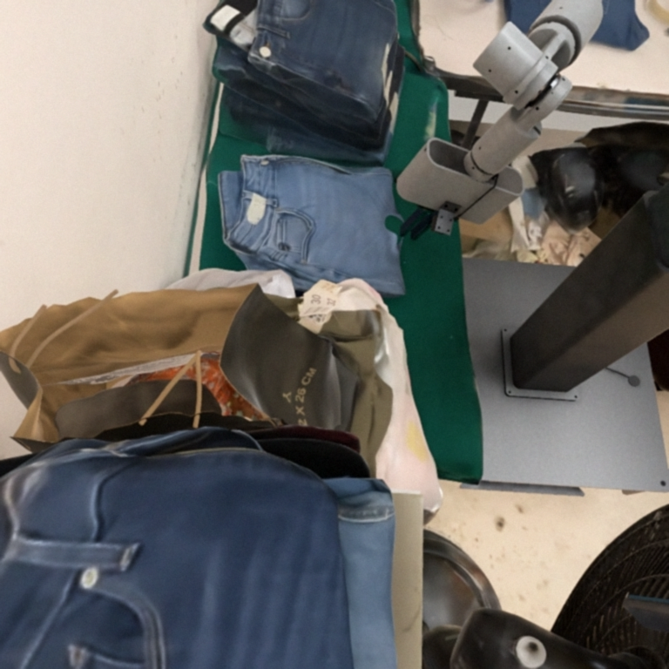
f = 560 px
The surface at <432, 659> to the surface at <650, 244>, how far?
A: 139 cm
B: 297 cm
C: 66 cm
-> C
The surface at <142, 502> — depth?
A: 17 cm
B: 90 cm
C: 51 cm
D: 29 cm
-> D
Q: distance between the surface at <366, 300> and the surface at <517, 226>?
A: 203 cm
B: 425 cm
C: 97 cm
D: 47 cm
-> C
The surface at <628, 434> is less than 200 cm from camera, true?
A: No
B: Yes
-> B
